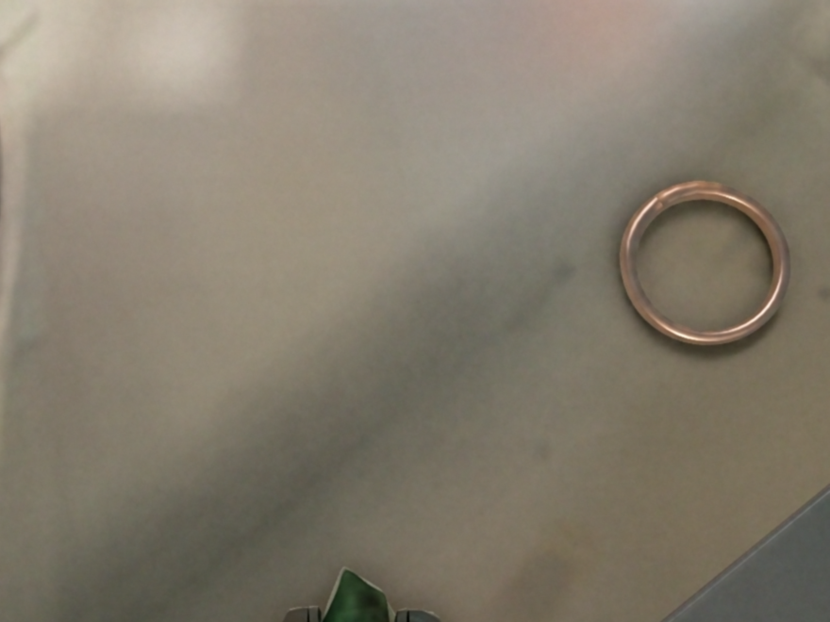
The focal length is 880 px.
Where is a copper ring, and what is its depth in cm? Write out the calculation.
Pixel: (661, 203)
Edges: (627, 225), (781, 302)
Span in pixels = sqrt((781 - 627)**2 + (302 - 225)**2) = 172 px
Real span ~ 2.1 cm
Distance = focal length * real span / span in pixels = 880 * 2.1 / 172 = 10.7 cm
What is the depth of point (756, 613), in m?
0.105
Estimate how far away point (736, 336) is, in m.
0.107
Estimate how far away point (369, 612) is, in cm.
8.7
